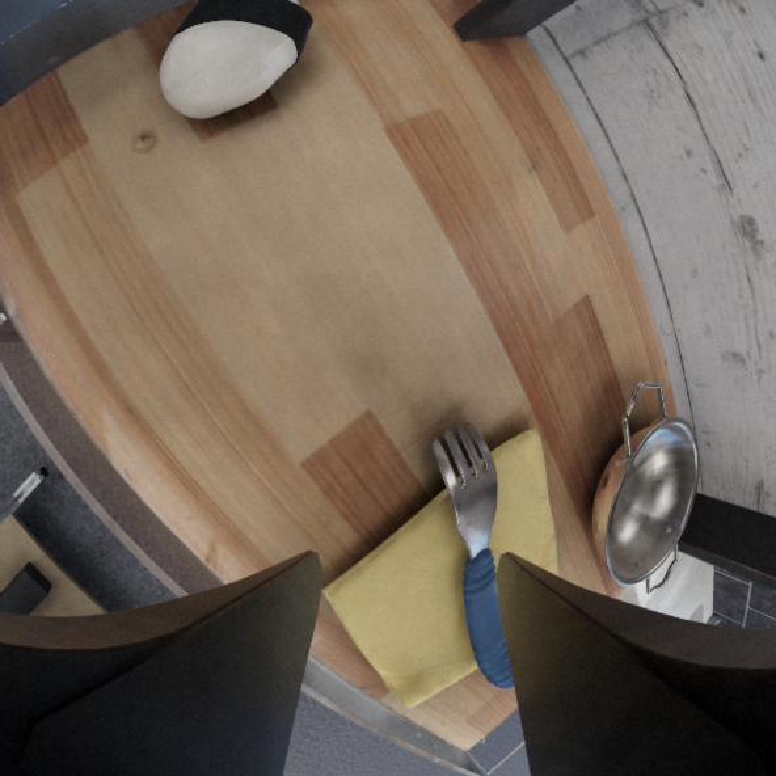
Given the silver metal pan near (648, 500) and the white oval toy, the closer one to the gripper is the white oval toy.
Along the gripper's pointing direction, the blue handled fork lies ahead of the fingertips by 4 centimeters.
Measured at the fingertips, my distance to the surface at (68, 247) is 14 centimeters.
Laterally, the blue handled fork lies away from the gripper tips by 2 centimeters to the right.
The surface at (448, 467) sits 4 centimeters from the gripper's fingertips.
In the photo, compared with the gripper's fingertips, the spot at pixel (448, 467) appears higher.
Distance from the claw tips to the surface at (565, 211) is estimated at 17 centimeters.
